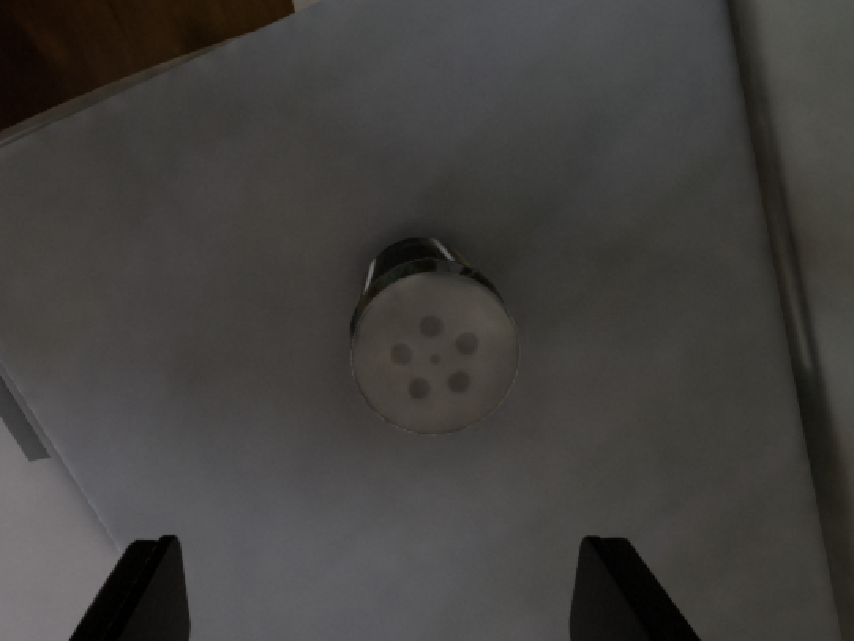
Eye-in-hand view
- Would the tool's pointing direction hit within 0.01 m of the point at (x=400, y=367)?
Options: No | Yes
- No
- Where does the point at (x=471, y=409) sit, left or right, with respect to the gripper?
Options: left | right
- right
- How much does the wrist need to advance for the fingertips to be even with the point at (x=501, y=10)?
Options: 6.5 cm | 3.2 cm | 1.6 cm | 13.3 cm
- 13.3 cm
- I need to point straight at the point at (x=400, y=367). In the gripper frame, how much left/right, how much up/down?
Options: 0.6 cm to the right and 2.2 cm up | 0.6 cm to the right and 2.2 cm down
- 0.6 cm to the right and 2.2 cm up
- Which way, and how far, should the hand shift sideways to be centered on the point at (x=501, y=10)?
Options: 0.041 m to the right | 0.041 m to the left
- 0.041 m to the right
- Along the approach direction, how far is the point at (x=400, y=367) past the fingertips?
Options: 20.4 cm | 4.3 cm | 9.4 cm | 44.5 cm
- 4.3 cm
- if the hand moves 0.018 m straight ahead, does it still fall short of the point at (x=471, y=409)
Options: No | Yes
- Yes
